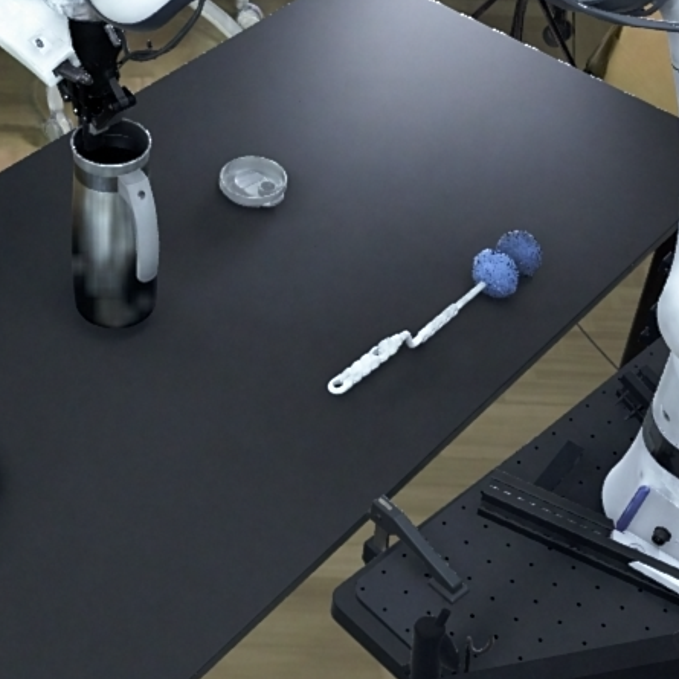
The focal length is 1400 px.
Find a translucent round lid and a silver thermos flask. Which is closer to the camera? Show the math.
Translucent round lid: pixel (266, 174), depth ~ 182.0 cm
Silver thermos flask: pixel (99, 176), depth ~ 142.0 cm
Compare the depths: 142.0 < 182.0
Closer to the camera: silver thermos flask
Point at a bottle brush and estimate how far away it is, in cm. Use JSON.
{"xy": [498, 267], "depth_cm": 163.7}
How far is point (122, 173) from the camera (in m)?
1.419
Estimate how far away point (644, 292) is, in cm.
198.8
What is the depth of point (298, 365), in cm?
158.3
